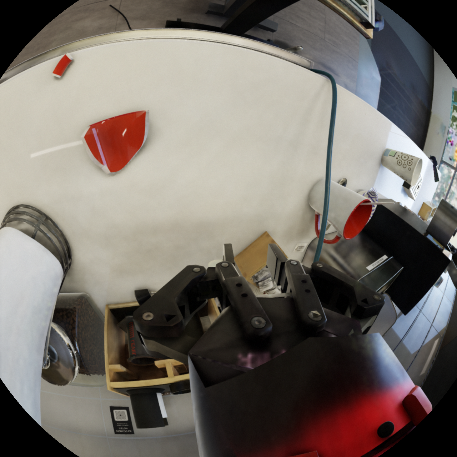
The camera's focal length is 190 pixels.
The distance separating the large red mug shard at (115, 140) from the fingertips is 21.2 cm.
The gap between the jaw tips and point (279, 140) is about 20.9 cm.
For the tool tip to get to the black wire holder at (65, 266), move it 29.6 cm to the left, 6.1 cm down and 6.4 cm forward.
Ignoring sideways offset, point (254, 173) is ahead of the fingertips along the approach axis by 15.5 cm.
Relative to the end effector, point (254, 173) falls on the right.
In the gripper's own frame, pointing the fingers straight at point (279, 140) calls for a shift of 7.3 cm to the right and 12.5 cm up.
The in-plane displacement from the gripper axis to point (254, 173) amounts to 3.2 cm to the right and 6.7 cm up.
